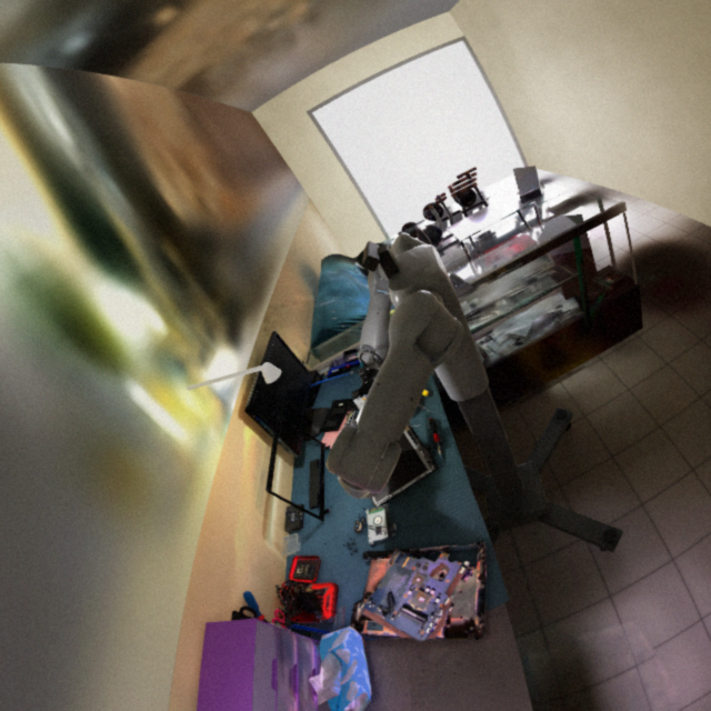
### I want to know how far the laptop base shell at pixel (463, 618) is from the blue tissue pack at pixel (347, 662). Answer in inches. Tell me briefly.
Straight line: 11 inches.

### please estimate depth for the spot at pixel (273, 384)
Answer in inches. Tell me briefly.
Depth: 52 inches.

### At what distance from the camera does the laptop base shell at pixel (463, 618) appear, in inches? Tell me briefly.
Maybe 25 inches.

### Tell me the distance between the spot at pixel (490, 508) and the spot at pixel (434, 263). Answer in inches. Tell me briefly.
They're about 45 inches apart.

